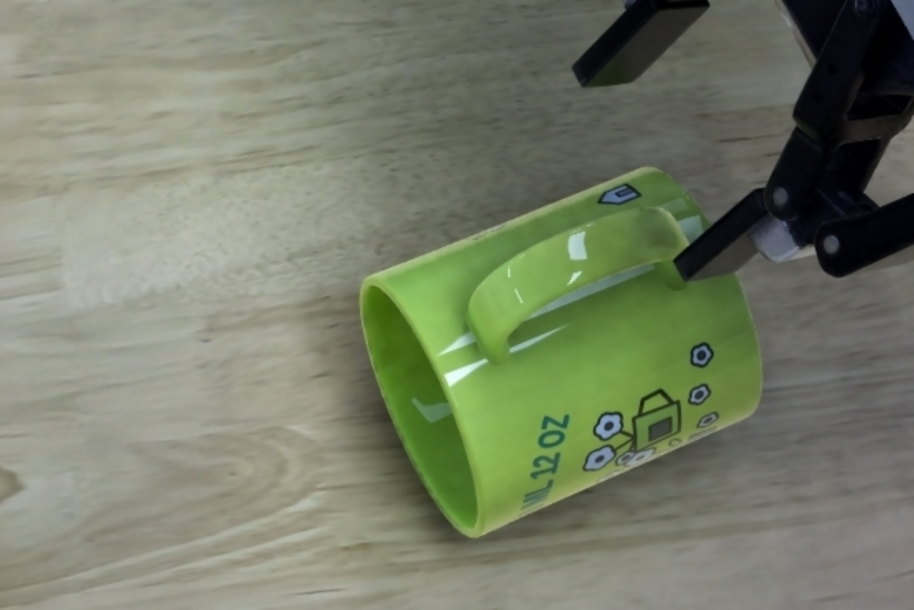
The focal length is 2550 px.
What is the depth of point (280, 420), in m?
0.818
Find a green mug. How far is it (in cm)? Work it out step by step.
Location: (583, 288)
Edge pixels: (510, 220), (618, 474)
Span in the image = sqrt((618 - 510)**2 + (474 - 220)**2) = 276 px
Physical span ~ 8.2 cm
Depth = focal length * physical span / span in the image = 2550 * 8.2 / 276 = 75.8 cm
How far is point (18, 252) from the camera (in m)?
0.856
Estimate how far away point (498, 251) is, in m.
0.754
